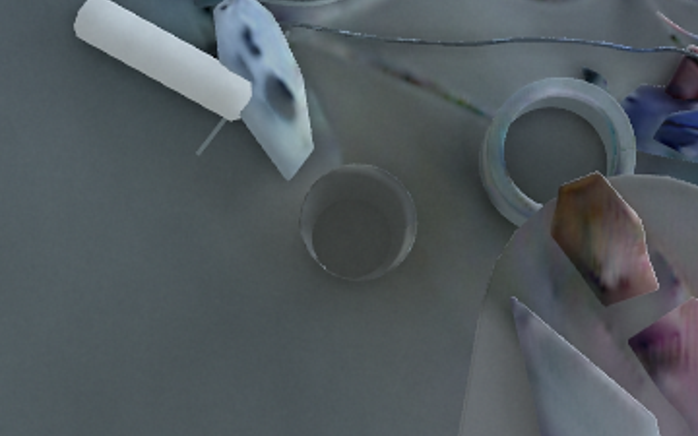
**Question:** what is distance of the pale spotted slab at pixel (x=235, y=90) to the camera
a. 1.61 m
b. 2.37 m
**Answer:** a.

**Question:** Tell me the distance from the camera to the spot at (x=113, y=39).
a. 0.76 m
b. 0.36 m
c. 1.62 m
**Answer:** c.

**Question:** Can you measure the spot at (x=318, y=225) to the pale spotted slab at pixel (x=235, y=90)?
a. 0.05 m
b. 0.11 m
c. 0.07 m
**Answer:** b.

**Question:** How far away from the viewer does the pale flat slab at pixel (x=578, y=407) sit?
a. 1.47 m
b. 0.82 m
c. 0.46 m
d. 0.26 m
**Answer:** a.

